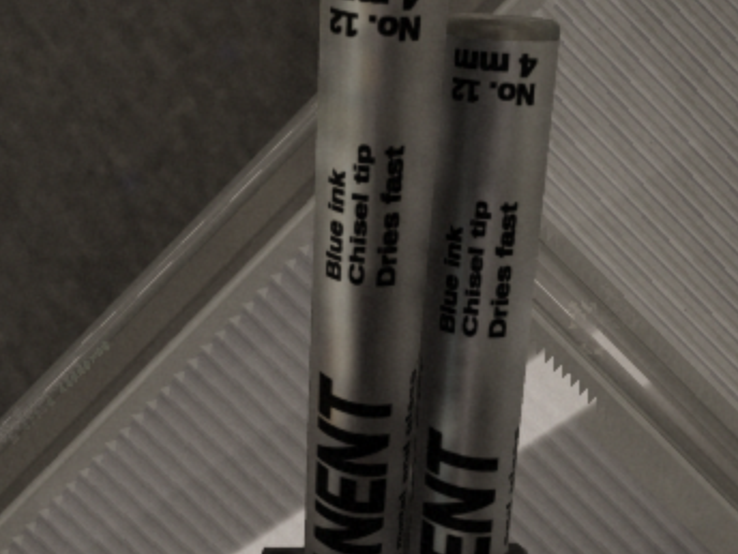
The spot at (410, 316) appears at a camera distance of twelve centimetres.
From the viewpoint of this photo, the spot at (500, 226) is twelve centimetres away.
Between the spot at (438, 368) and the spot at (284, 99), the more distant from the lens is the spot at (284, 99).
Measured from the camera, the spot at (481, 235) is twelve centimetres away.
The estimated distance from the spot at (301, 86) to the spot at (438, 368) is seven centimetres.
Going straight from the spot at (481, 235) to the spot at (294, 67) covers seven centimetres.
